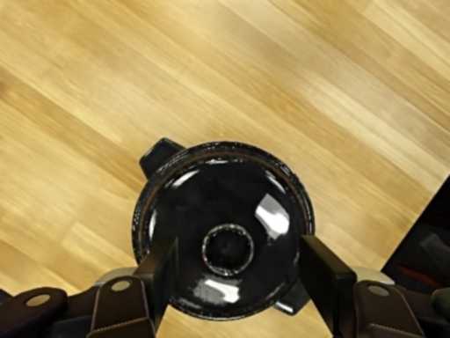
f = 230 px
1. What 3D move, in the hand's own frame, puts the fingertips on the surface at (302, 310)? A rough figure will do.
7 cm right, then 10 cm down, then 11 cm forward.
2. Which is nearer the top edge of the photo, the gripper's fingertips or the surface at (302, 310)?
The gripper's fingertips.
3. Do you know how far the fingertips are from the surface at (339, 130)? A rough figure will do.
17 cm.
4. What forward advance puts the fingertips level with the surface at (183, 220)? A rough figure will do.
3 cm.
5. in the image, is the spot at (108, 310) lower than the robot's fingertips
Yes.
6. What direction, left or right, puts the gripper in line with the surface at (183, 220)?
Left.
